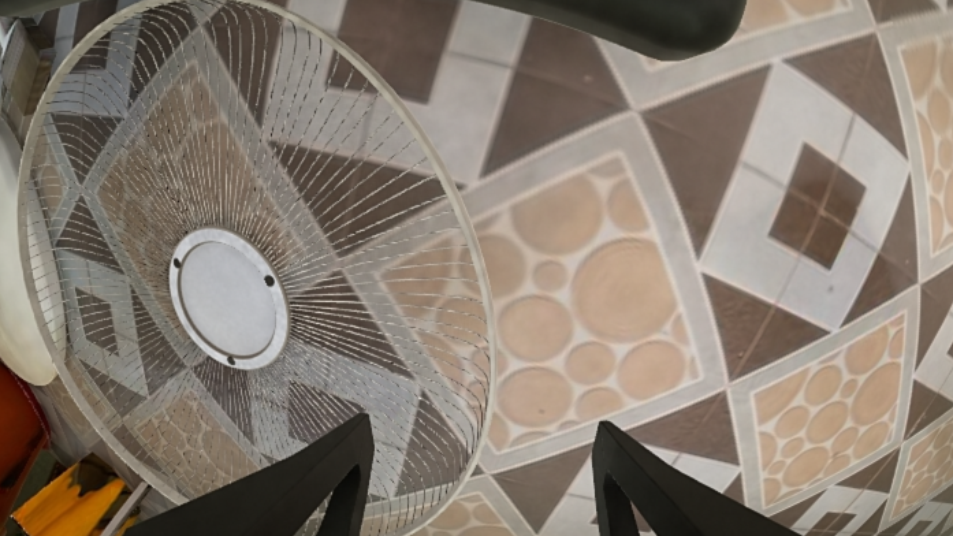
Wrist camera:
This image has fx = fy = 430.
Operator: The surface at (241, 320) is on the left or the right of the end effector? Answer in a sentence.
Robot: The surface at (241, 320) lies to the gripper's left.
Operator: Determine the vertical component, in the gripper camera image, of the surface at (672, 4)'s offset from the gripper's pointing line. Use cm. Answer in a sentence.
Robot: The gripper-frame vertical offset from the gripper line to the surface at (672, 4) comes out to 12.7cm up.
Operator: How far from the camera would you say the surface at (241, 320) is in cm? Answer in a sentence.
Robot: From the viewpoint of this photo, the surface at (241, 320) is 30.4cm away.
Operator: My fingers vs the surface at (672, 4): how far apart, left to right in cm? Answer in a sentence.
Robot: Seen from the wrist camera, the surface at (672, 4) is offset from the fingertips by 6.0cm right.
